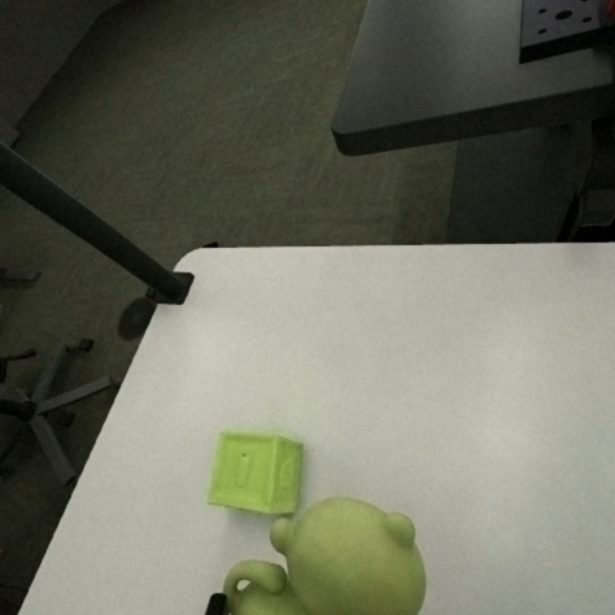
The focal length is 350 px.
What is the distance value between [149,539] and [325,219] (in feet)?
4.224

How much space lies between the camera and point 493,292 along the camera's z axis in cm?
31.4

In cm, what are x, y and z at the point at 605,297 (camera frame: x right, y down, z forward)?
(22.4, -0.7, 28.2)

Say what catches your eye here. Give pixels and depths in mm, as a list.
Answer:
- lime green cube (241,471): 261 mm

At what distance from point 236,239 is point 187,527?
4.594 ft

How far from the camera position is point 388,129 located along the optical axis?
307 mm

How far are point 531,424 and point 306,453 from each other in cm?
17.2

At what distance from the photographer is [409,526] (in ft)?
0.374

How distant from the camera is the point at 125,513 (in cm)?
33.9

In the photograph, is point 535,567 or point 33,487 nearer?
point 535,567

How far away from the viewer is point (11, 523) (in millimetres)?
1313

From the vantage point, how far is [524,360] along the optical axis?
28.1 centimetres

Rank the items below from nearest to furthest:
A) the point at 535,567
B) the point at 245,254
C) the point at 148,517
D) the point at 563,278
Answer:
the point at 535,567 → the point at 563,278 → the point at 148,517 → the point at 245,254

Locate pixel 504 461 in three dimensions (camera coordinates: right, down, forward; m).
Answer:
(0.137, 0.109, 0.255)

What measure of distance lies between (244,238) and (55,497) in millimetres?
1310

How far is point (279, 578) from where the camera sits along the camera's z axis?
0.127 metres

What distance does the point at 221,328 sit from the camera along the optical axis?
0.405 meters

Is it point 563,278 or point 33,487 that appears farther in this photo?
point 33,487
